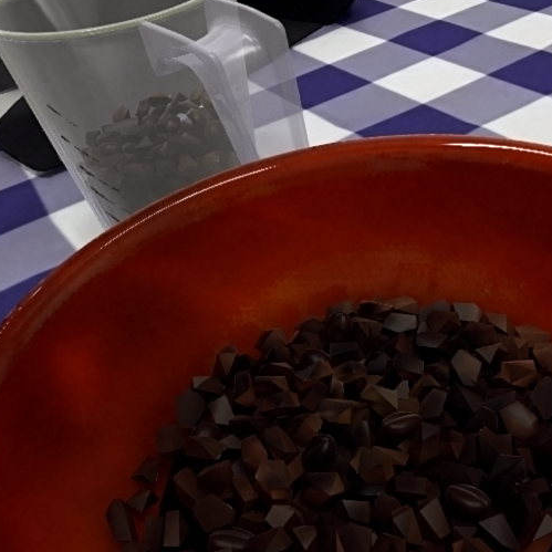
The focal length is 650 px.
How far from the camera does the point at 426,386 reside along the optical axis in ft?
0.49

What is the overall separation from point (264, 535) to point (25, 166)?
0.857ft

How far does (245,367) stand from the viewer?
0.17m

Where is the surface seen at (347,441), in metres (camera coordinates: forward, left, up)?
(0.144, -0.017, -0.038)

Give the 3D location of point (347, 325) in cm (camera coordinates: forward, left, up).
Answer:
(16.9, -2.0, -1.3)

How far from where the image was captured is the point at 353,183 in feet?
0.59

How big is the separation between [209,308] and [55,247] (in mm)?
118

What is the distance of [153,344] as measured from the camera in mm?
169

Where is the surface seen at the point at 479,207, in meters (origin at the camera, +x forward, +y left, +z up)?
(0.171, -0.056, 0.019)

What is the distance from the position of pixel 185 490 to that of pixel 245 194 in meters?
0.08

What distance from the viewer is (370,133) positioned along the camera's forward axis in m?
0.30

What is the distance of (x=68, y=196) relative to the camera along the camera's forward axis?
0.999 ft

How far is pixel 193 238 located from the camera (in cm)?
17.3

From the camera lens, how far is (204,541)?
143 mm

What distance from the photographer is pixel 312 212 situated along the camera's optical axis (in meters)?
0.18
